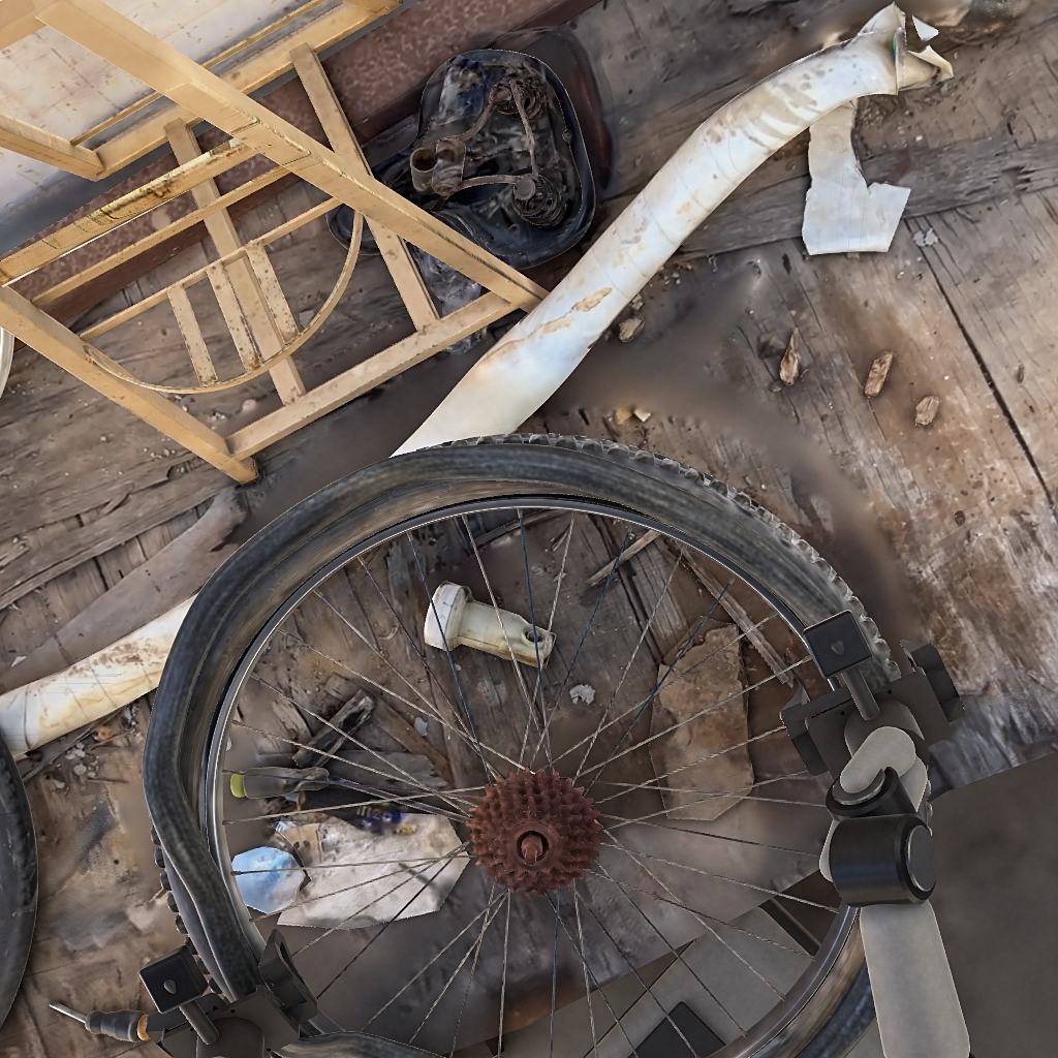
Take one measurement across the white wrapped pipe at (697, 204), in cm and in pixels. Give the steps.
True size ≈ 54.7 cm
Edge pixels: (418, 427), (906, 38)
Size in the image = √((906 - 418)² + (427 - 38)²) = 624 px
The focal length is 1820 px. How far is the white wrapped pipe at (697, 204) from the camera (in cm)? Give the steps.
Distance from the camera = focal length × true size / size in the image = 1820 × 54.7 / 624 = 159.5 cm
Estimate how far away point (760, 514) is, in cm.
149.6
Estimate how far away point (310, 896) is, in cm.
172.0
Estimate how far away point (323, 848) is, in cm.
172.3
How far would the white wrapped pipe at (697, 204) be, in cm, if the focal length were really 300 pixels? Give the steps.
Distance from the camera = focal length × true size / size in the image = 300 × 54.7 / 624 = 26.3 cm
